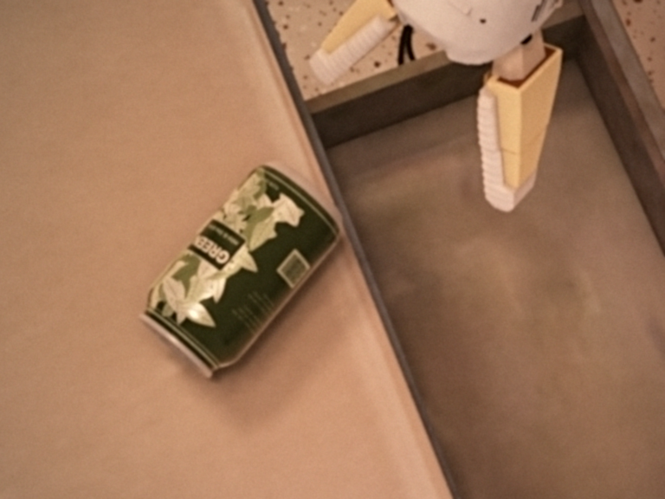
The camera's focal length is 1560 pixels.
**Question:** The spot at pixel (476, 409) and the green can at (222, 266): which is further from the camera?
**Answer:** The spot at pixel (476, 409)

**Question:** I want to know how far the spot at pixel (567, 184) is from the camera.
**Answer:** 56 inches

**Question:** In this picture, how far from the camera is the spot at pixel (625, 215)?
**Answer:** 56 inches

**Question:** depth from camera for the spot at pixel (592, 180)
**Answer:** 56 inches

